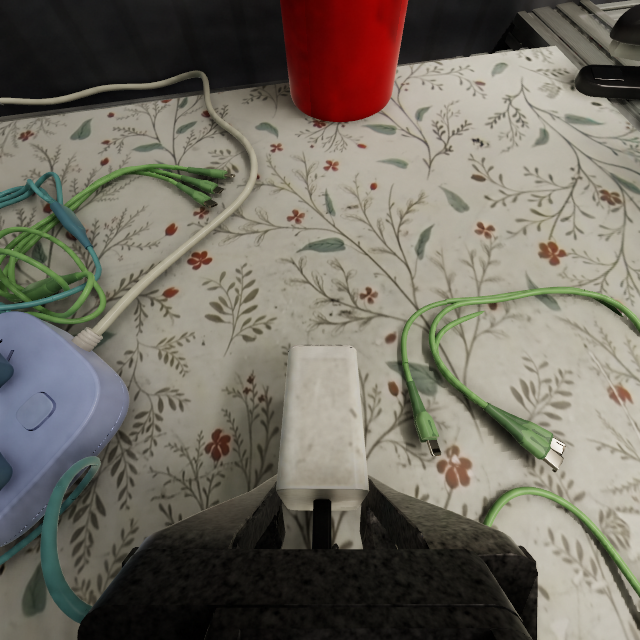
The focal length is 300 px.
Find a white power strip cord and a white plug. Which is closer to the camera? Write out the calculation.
White power strip cord: pixel (237, 135), depth ≈ 26.1 cm
White plug: pixel (324, 464), depth ≈ 10.0 cm
Depths: 10.0 < 26.1
Closer to the camera: white plug
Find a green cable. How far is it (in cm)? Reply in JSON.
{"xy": [551, 448], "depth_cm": 14.8}
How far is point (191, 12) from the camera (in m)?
0.311
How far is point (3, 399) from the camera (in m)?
0.147
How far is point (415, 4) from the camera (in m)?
0.335
